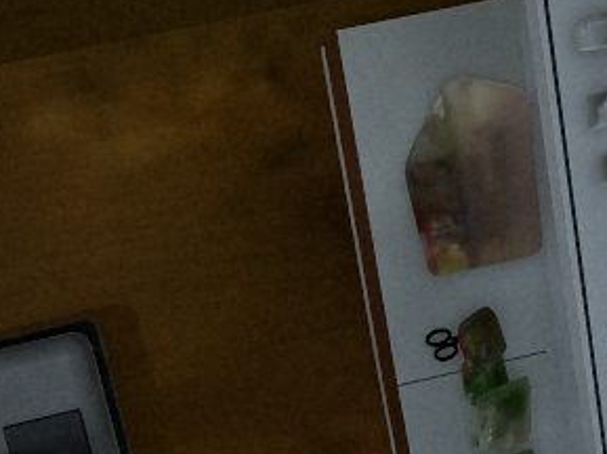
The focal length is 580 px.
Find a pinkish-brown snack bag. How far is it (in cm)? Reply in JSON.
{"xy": [490, 150], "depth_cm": 112.1}
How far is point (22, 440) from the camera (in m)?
1.096
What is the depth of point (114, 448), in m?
1.148
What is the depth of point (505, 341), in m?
1.156
